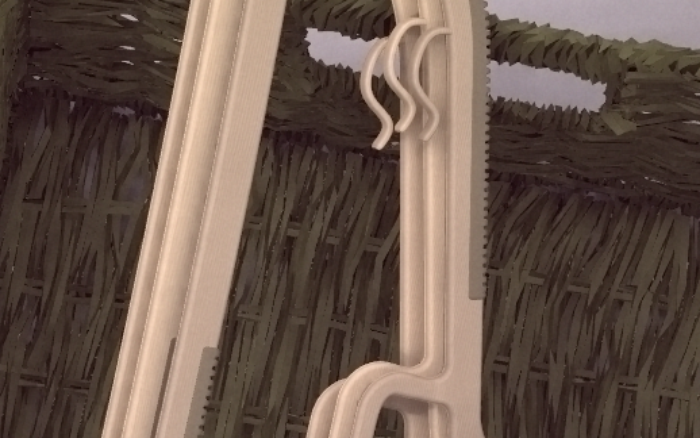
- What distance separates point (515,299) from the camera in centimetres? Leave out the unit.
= 93.4
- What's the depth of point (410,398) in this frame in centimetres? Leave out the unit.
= 83.1
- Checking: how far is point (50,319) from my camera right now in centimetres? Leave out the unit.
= 92.8
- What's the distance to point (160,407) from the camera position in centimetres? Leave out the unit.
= 80.1
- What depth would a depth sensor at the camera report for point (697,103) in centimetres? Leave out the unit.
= 86.0
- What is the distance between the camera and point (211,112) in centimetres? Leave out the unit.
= 79.9
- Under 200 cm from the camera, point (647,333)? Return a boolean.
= True
